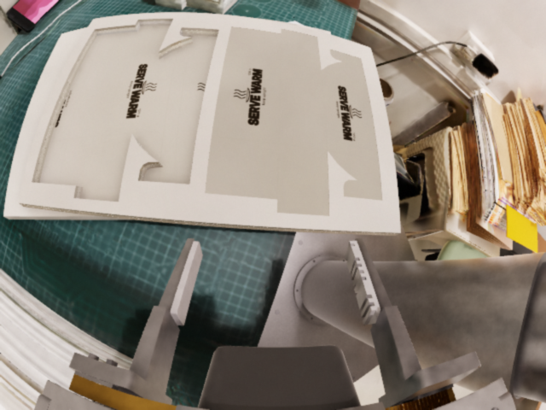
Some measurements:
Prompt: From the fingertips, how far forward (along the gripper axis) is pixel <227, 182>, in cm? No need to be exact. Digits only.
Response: 10

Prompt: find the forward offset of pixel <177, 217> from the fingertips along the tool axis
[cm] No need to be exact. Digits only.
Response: 7

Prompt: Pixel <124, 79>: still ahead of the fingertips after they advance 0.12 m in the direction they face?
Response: yep

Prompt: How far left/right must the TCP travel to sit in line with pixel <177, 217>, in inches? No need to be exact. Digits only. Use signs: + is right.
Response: -3

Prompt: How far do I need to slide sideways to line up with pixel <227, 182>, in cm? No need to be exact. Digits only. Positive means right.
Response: -4

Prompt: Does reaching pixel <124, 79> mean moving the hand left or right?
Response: left

